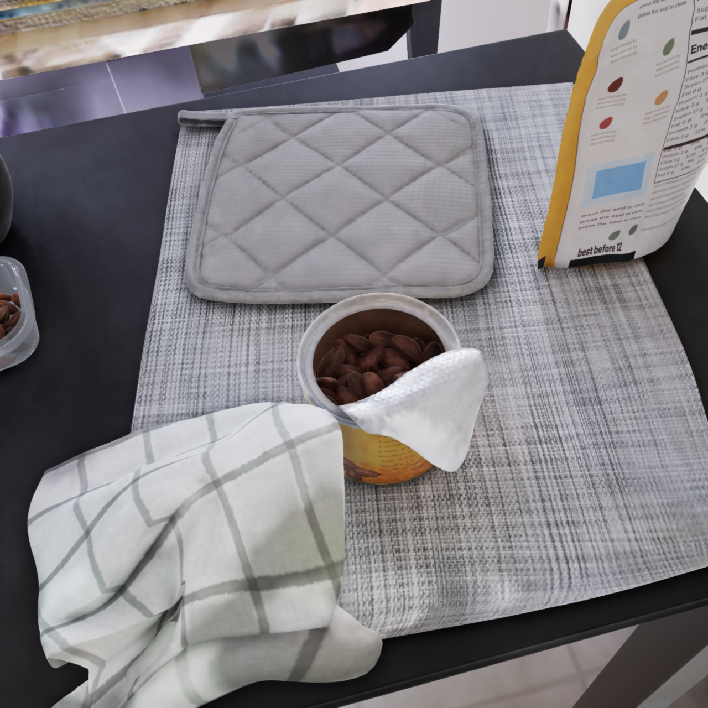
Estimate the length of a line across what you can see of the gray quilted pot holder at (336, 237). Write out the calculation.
Physical span ≈ 21.3 cm
Edge pixels: (196, 208), (490, 198)
Span in pixels = √((490 − 196)² + (208 − 198)²) = 294 px
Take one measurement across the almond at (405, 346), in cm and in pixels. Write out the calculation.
Physical span ≈ 2.0 cm
Edge pixels: (392, 337), (421, 356)
Span in pixels = √((421 − 392)² + (356 − 337)²) = 35 px
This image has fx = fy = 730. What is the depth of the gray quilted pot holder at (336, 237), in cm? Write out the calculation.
Distance from the camera = focal length × physical span / span in pixels = 730 × 21.3 / 294 = 52.9 cm
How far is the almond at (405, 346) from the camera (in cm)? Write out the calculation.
Distance from the camera = focal length × physical span / span in pixels = 730 × 2.0 / 35 = 41.7 cm
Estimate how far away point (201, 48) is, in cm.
78.6
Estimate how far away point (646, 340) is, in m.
0.446
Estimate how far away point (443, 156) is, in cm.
54.9
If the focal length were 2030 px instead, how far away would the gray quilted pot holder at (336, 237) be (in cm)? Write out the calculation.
Distance from the camera = focal length × physical span / span in pixels = 2030 × 21.3 / 294 = 147.1 cm
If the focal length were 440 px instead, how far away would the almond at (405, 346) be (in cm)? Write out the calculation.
Distance from the camera = focal length × physical span / span in pixels = 440 × 2.0 / 35 = 25.1 cm
